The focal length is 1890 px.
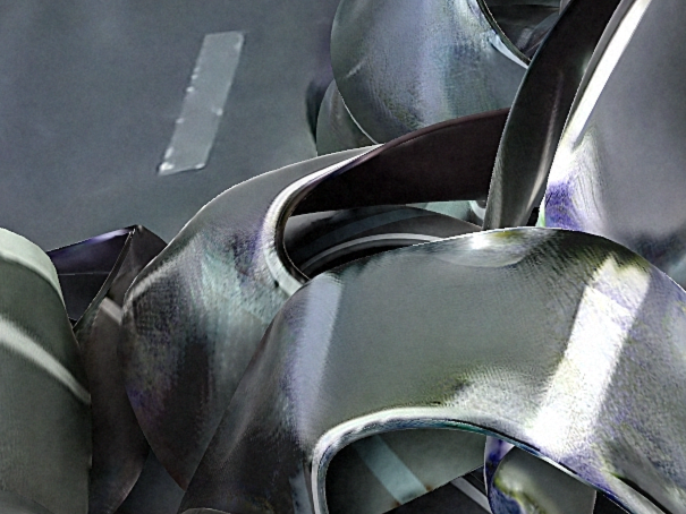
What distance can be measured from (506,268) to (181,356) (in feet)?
0.43

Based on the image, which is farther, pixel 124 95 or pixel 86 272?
pixel 124 95

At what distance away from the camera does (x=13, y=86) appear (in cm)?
76.2

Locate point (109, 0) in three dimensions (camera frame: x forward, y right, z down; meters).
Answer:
(0.786, -0.097, -0.107)

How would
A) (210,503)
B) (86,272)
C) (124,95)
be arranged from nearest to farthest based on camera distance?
(210,503)
(86,272)
(124,95)

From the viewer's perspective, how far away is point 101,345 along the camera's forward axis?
0.62m

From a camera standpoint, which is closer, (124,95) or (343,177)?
(343,177)

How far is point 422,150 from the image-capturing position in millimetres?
628

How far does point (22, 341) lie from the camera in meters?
0.58

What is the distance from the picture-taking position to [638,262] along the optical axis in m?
0.50

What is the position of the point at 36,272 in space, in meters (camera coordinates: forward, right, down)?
(0.584, -0.094, 0.005)

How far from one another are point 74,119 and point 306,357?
0.23 m

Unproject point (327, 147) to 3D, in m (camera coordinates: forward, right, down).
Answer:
(0.721, -0.006, -0.042)

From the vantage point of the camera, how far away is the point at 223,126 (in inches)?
29.00

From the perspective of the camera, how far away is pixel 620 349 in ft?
1.64

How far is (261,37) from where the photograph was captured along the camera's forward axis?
763mm

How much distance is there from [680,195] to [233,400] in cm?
15.8

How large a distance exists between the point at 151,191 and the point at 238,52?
7.6 cm

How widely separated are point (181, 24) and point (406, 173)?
171 millimetres

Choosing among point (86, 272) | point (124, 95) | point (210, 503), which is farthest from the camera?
point (124, 95)

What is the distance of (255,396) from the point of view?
57.7 cm

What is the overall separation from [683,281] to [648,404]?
45 millimetres
